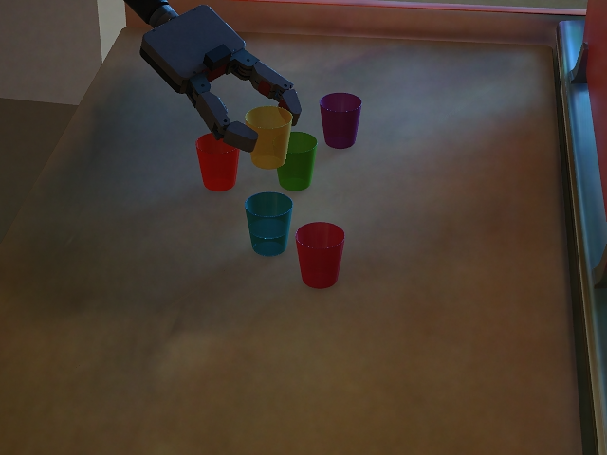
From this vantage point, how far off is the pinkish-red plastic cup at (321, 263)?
The camera is 6.9 feet from the pinkish-red plastic cup at (321, 263).
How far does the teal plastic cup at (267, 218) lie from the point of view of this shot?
Around 7.1 feet.
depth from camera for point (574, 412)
That's 6.2 feet.
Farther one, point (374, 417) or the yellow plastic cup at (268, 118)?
Probably the yellow plastic cup at (268, 118).
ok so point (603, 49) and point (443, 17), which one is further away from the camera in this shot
I'd go with point (443, 17).
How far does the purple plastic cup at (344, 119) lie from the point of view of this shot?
Roughly 8.2 feet from the viewpoint.
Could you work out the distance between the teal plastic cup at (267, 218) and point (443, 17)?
They're about 3.1 feet apart.
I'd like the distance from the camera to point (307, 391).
Close to 6.4 feet.
